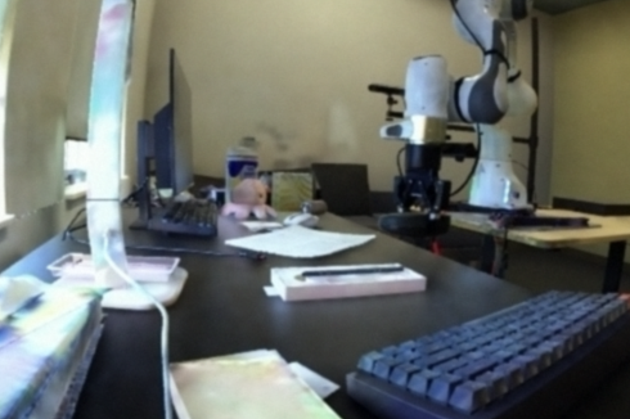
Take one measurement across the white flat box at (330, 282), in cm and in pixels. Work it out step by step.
Physical size: about 21.3 cm
Opposite edges: (274, 284), (426, 279)
Apparent size = sqrt((426 - 274)^2 + (284 - 279)^2) = 152 px
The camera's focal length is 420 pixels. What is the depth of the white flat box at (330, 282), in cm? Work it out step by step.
Distance from the camera = focal length * physical size / apparent size = 420 * 21.3 / 152 = 58.9 cm
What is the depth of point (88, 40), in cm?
142.9
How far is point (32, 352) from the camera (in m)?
0.22
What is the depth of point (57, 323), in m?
0.27
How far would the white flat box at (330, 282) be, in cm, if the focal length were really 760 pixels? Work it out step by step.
Distance from the camera = focal length * physical size / apparent size = 760 * 21.3 / 152 = 106.5 cm
